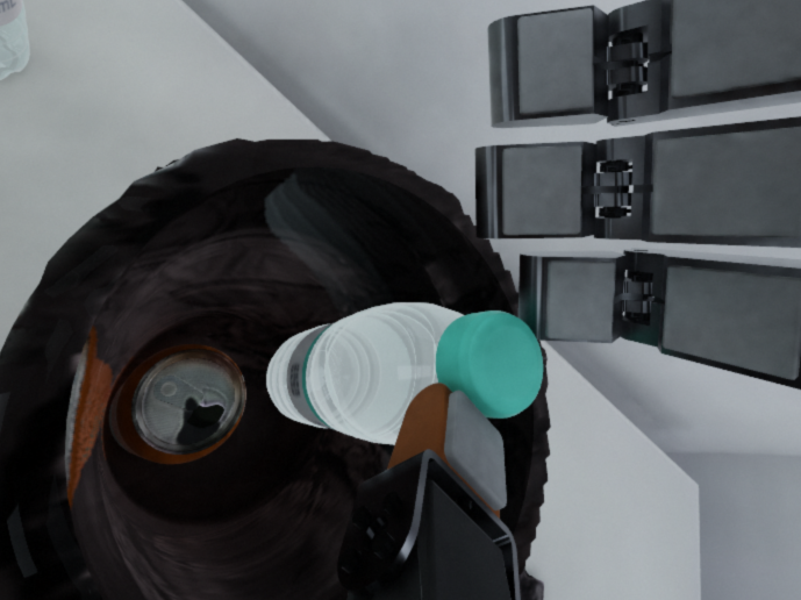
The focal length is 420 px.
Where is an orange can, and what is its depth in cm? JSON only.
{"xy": [163, 409], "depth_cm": 22.7}
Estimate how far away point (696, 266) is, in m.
0.12
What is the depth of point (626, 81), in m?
0.12
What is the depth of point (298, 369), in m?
0.22
